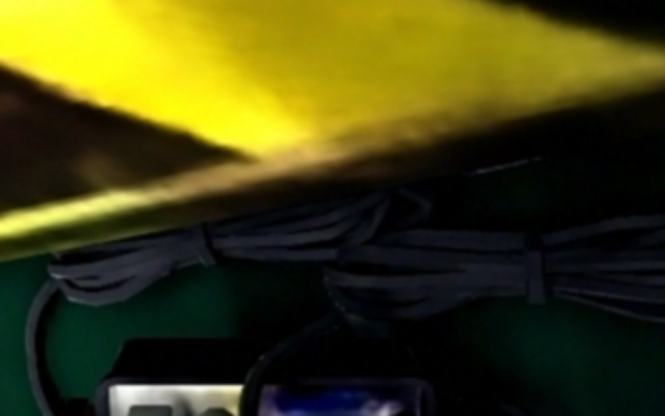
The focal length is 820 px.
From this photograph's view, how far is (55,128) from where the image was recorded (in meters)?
0.166

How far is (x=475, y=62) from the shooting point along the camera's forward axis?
0.472 ft

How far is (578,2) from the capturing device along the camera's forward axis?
0.134m

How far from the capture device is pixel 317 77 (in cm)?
15.0

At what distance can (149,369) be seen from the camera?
17.0 centimetres

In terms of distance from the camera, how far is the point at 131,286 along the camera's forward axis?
20.9cm

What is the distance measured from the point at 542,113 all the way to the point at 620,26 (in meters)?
0.021

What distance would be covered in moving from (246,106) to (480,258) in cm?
6.4

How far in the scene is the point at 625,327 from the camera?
0.656 ft

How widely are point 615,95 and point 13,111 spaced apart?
0.116 m

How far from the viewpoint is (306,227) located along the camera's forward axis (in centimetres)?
19.1

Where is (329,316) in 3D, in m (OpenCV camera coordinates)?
(-0.001, 0.022, 0.173)

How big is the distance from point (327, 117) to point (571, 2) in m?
0.048

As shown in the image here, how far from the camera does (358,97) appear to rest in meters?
0.152

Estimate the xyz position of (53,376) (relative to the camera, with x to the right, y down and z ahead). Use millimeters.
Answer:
(-84, 51, 244)

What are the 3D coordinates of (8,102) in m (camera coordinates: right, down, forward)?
(-0.067, -0.022, 0.163)

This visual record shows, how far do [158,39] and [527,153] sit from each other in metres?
0.072
